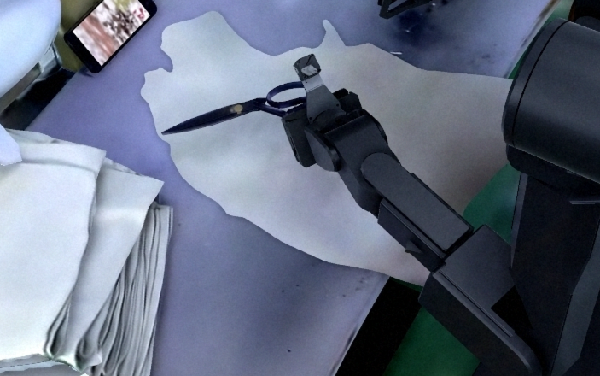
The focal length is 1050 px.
The distance from the camera to the black smartphone at (109, 14) is 5.5ft.
In this image, the depth of the white sleeve board at (8, 32) is roughly 5.0ft.
Measured point to point, the white sleeve board at (8, 32) and the dark scissors at (248, 106) are 1.2ft apart.
Pixel (195, 78) sits 5.4ft from the camera.
Measured from the camera, the dark scissors at (248, 106) is 4.8ft away.
Pixel (527, 248) is at a depth of 3.4ft.
Pixel (303, 196) and pixel (121, 39) sit about 1.4ft from each other.
Pixel (303, 196) appears at a camera distance of 4.8ft.
